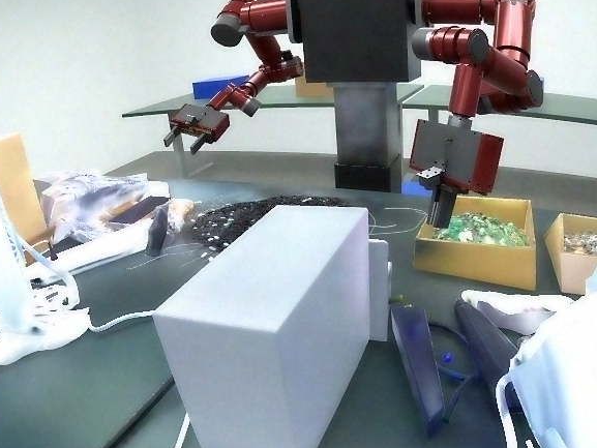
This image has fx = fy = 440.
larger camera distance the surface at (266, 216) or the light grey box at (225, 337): The surface at (266, 216)
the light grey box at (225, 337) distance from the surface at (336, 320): 5.4 in
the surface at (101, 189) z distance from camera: 39.6 in
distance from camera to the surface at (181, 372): 14.0 in
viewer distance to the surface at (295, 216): 19.0 in
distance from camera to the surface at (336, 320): 16.5 in
